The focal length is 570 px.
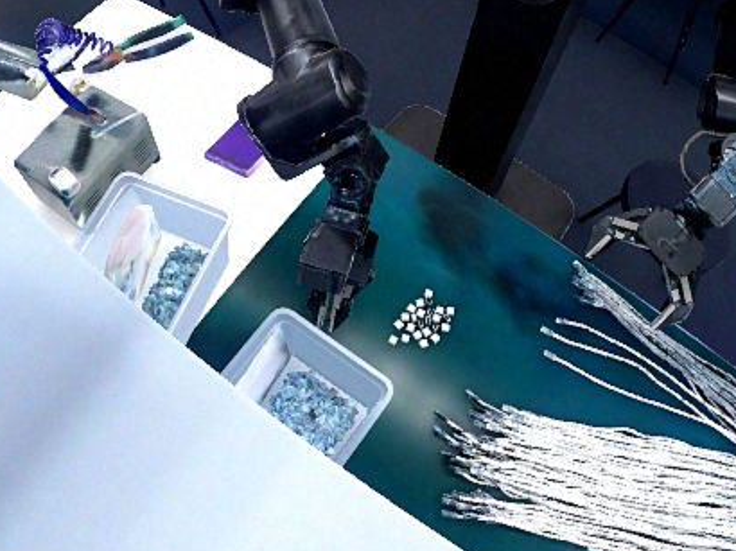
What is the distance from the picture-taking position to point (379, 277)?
2.578ft

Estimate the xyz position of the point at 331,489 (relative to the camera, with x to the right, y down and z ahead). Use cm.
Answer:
(-1.8, 10.1, 25.4)

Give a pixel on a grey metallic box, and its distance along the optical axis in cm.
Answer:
(87,144), 72.3 cm

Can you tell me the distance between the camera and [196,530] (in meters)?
0.240

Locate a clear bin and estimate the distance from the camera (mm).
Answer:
[363,383], 635 mm

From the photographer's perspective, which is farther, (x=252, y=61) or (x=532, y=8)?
(x=252, y=61)

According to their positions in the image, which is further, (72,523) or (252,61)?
(252,61)

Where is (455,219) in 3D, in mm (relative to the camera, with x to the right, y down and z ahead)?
(129, -83, 835)

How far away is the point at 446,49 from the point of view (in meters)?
2.012

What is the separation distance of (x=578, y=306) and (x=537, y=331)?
8.1 centimetres

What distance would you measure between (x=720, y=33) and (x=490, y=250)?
0.456 meters

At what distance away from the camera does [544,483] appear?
67.7 cm

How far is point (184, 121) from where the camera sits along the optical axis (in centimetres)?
87.8

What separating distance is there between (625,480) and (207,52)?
38.26 inches

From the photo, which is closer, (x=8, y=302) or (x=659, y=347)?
(x=8, y=302)

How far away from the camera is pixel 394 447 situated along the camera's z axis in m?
0.687

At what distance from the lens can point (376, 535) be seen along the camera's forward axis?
246 mm

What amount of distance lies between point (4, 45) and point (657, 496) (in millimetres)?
1314

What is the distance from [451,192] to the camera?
0.855m
